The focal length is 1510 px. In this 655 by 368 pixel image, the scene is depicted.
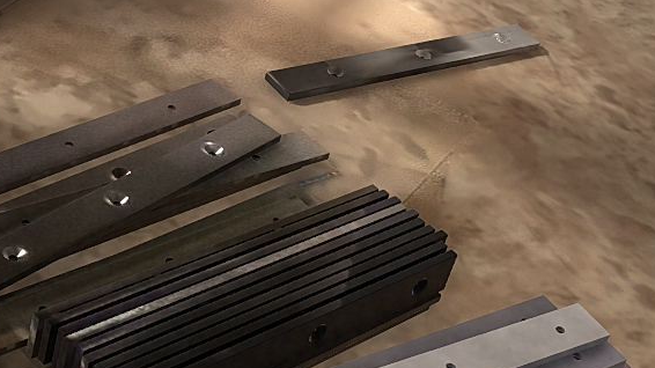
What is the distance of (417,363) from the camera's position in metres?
0.59

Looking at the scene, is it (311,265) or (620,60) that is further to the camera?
(620,60)

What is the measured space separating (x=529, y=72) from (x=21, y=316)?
0.39 meters

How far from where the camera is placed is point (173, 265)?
0.61 metres

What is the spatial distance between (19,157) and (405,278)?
0.18 meters

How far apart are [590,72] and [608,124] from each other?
5.3 centimetres

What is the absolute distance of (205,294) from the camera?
59.8 cm

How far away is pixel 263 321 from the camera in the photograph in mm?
594

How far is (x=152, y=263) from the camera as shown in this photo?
2.070 ft

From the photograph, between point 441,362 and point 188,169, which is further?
point 188,169

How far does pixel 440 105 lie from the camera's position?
0.81 meters

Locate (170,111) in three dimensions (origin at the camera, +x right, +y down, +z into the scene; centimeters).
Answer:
(-7.7, -3.5, 73.8)

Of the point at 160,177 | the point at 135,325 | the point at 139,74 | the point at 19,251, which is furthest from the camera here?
the point at 139,74

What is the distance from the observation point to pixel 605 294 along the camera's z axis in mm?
718

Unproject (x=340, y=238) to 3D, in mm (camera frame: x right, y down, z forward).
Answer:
(6, 24, 649)

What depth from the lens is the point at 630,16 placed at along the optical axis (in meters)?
0.96

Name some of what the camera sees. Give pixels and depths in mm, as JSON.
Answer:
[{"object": "dark metal bar", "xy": [85, 299], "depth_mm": 578}]

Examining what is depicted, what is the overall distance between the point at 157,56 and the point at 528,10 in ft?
0.85
